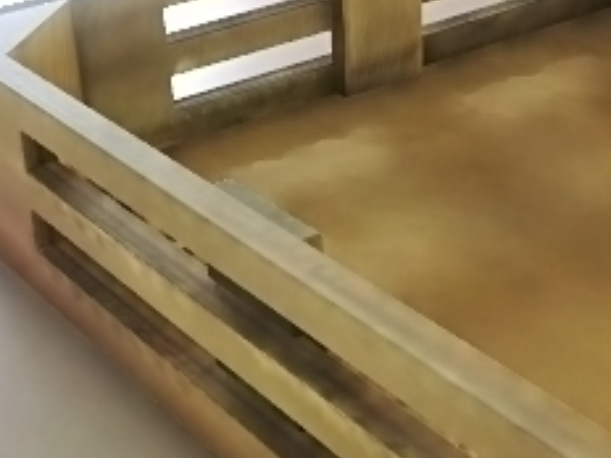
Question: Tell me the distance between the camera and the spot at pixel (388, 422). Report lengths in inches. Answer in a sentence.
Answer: Along the camera's viewing axis, the spot at pixel (388, 422) is 8.8 inches out.

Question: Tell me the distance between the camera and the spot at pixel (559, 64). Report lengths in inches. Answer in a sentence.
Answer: Along the camera's viewing axis, the spot at pixel (559, 64) is 17.5 inches out.

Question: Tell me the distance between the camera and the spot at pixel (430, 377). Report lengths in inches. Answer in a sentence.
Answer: Along the camera's viewing axis, the spot at pixel (430, 377) is 7.9 inches out.

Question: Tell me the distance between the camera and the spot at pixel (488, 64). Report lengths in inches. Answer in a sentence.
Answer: Along the camera's viewing axis, the spot at pixel (488, 64) is 17.7 inches out.

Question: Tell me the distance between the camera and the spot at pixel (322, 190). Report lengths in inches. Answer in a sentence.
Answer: Along the camera's viewing axis, the spot at pixel (322, 190) is 14.6 inches out.

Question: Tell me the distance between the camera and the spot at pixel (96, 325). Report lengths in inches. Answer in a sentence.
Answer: Along the camera's viewing axis, the spot at pixel (96, 325) is 12.1 inches out.

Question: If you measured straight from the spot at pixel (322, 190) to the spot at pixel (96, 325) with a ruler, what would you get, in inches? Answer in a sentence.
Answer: From the spot at pixel (322, 190) to the spot at pixel (96, 325) it is 3.4 inches.

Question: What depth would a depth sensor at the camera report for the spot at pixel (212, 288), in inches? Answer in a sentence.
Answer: From where the picture was taken, the spot at pixel (212, 288) is about 10.4 inches away.

